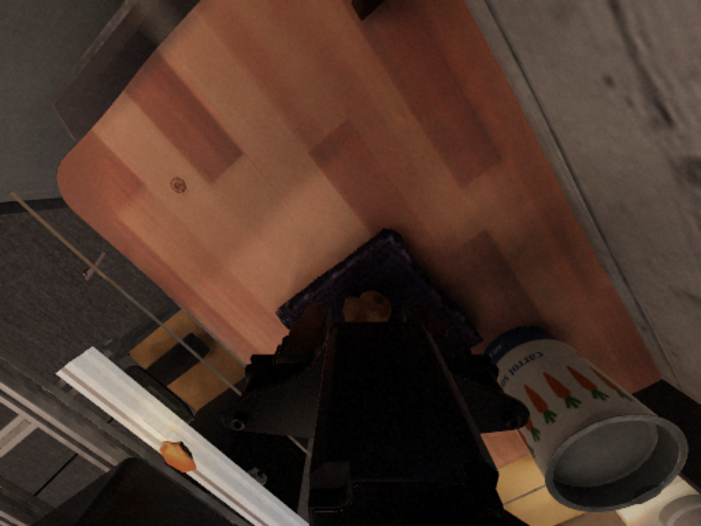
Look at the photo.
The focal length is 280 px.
Prompt: Depth to the soup can at pixel (570, 404), please. [meters] Tell me briefly.
Response: That's 0.137 metres.

Prompt: Compute the depth of point (196, 89) in camera coordinates. [meters] Tell me briefly.
Response: Approximately 0.151 metres.

Prompt: What distance separates point (141, 370) from the camera (meters)? Tell me briefly.
Response: I'd say 0.234 metres.

Prompt: Are the camera and point (416, 193) separated by more than 0.3 metres?
Response: no

Prompt: Find the distance between point (130, 506) and the camera. [meters] Tell me briefly.
Response: I'd estimate 0.217 metres.

Prompt: Is point (481, 34) less than 0.2 metres out from the lens?
Response: yes

